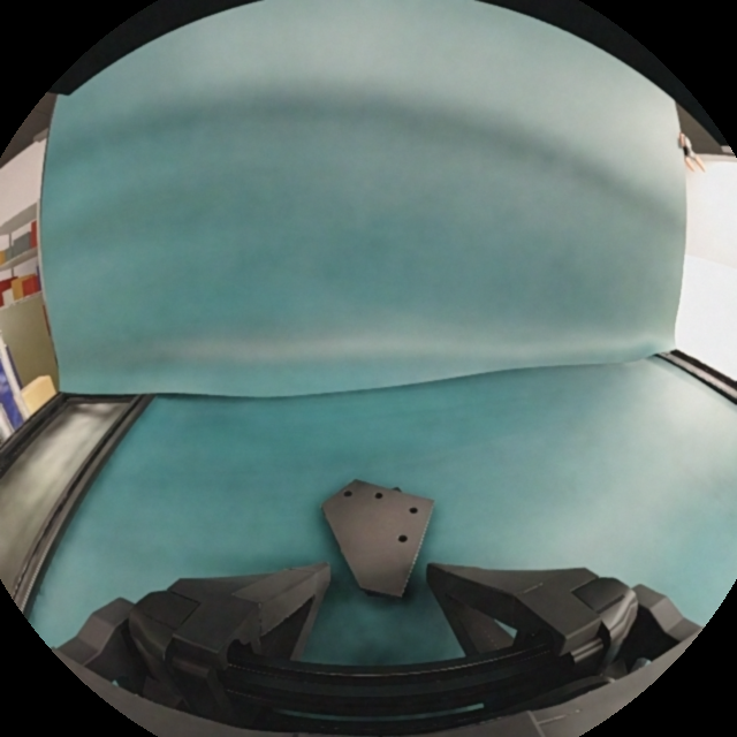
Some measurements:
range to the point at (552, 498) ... 155 mm.
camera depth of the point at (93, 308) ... 229 mm.
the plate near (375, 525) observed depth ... 139 mm.
